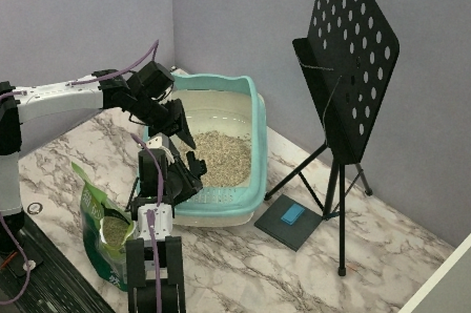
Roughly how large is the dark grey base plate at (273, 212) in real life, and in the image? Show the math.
True size ≈ 12.7 cm
Edges: (268, 208), (310, 235)
Size in the image = √((310 − 268)² + (235 − 208)²) = 50 px
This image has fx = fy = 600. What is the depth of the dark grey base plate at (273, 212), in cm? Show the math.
Depth = focal length × true size / size in the image = 600 × 12.7 / 50 = 152.4 cm
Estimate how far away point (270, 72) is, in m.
1.689
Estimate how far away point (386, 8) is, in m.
1.292
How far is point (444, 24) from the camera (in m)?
1.204
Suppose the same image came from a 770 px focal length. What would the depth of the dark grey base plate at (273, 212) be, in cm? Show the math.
Depth = focal length × true size / size in the image = 770 × 12.7 / 50 = 195.6 cm
